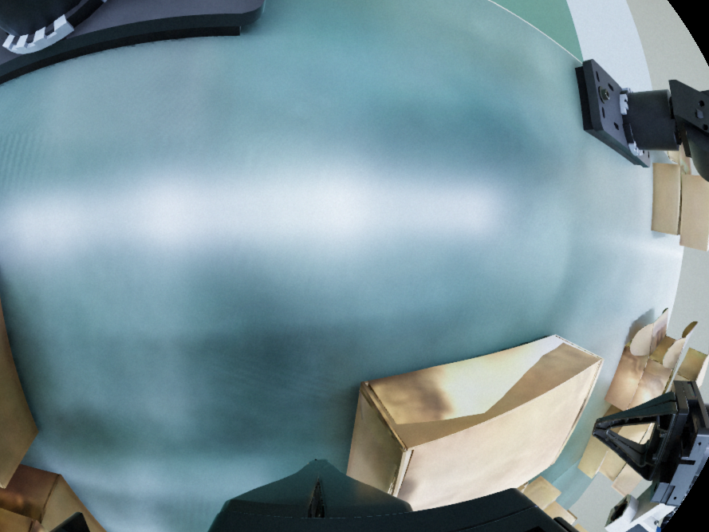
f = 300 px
Question: How far is pixel (x=169, y=503) laterally from where the fingertips are? I need it in mm. Reply in plain English.
Answer: To be in line with pixel (x=169, y=503), the fingertips should slide 109 millimeters left.

Question: to reach pixel (x=524, y=138) the gripper should move how much each direction in its frame
I need it in mm. Reply in plain English.
Answer: For the tool tip to get to pixel (x=524, y=138), move it 136 millimeters right, 181 millimeters up and 20 millimeters forward.

Question: Lateral offset direction of pixel (x=498, y=341) relative to the TCP: left or right? Reply in plain English.
Answer: Relative to my fingers, pixel (x=498, y=341) is on my right.

